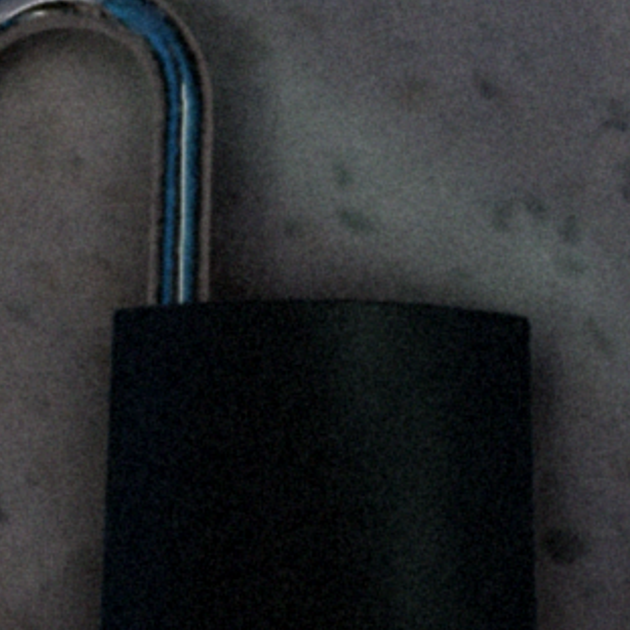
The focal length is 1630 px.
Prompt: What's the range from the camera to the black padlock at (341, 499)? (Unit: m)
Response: Close to 0.117 m.

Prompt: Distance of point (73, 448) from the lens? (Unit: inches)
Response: I'd estimate 5.1 in.

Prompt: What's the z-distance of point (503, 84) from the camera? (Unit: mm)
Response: Looks like 144 mm.

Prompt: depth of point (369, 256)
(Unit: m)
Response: It's roughly 0.138 m from the lens.

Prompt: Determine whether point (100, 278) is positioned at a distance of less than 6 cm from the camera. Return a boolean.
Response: false

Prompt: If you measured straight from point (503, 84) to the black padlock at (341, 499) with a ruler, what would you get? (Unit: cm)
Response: Just about 4.5 cm.

